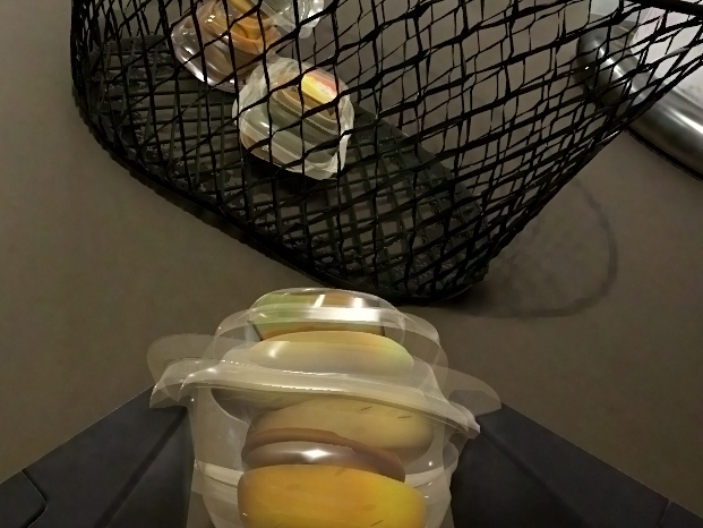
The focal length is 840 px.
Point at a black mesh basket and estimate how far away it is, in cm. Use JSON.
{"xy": [127, 144], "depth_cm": 25.1}
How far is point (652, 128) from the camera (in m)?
0.412
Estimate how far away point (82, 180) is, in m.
0.234
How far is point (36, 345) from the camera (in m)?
0.181
